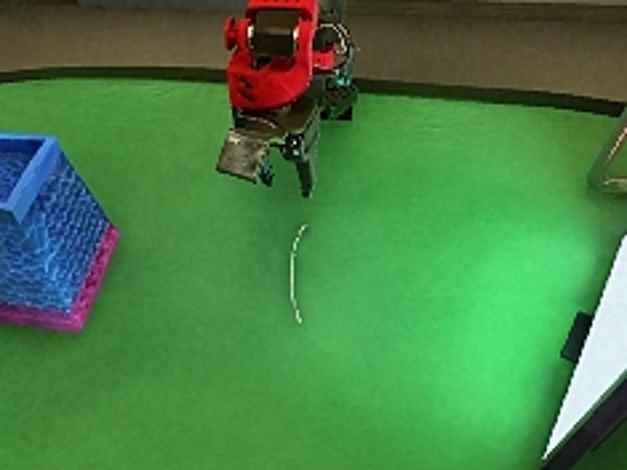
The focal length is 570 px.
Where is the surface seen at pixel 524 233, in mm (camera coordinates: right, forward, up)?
(203, 627, 4)

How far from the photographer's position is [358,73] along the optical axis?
2124 millimetres

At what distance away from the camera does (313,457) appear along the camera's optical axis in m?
0.46

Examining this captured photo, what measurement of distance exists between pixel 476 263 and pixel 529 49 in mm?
1913

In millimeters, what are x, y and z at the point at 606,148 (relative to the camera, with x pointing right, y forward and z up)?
(280, 624, 89)

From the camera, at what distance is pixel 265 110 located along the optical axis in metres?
0.47

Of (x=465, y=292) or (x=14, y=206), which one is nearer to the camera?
(x=14, y=206)

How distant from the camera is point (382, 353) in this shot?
20.62 inches

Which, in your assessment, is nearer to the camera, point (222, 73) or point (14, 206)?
point (14, 206)

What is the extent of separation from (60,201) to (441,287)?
365 millimetres

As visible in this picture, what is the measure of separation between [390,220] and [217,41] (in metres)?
1.86

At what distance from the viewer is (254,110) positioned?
0.46 m

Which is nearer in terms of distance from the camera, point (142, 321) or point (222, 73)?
point (142, 321)

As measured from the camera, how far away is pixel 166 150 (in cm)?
67.7

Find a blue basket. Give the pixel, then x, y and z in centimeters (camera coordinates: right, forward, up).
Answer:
(6, 225), at (-24.7, 41.8, 0.7)

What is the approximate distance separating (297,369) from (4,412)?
255 millimetres

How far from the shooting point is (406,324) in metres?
0.55

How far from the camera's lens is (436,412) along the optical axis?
19.41 inches
